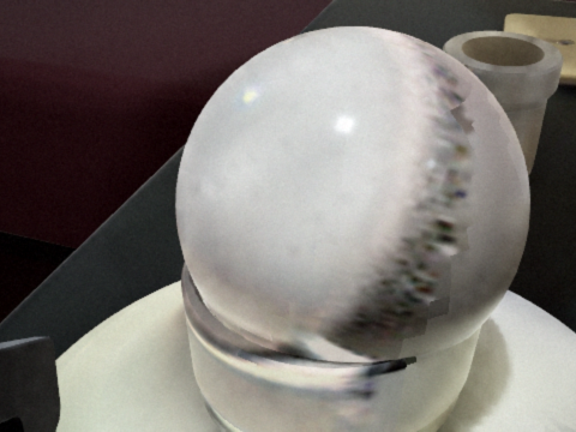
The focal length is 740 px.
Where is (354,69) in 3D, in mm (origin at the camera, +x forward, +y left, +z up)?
(103, -9, 20)

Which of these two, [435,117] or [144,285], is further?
[144,285]

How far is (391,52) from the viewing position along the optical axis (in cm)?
10.6

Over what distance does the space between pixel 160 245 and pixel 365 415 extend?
135mm

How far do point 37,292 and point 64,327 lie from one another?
20mm

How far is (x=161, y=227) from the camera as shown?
0.244 m

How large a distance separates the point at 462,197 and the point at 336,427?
4.1cm

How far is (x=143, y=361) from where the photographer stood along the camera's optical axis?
15.0 cm

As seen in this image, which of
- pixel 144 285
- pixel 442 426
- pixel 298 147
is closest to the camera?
pixel 298 147

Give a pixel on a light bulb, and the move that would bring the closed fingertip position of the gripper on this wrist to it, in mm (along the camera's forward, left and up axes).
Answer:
(287, 231), offset (-20, 7, 24)

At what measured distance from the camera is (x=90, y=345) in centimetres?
17.2

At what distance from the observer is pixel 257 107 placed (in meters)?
0.104

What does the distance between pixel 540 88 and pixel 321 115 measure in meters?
0.162

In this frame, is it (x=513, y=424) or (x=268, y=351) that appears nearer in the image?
(x=268, y=351)

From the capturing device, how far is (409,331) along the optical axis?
0.340ft

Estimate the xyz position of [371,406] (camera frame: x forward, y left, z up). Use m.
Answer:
(0.112, -0.013, -0.029)

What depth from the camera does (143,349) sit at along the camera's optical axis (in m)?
0.154

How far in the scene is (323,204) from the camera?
97mm
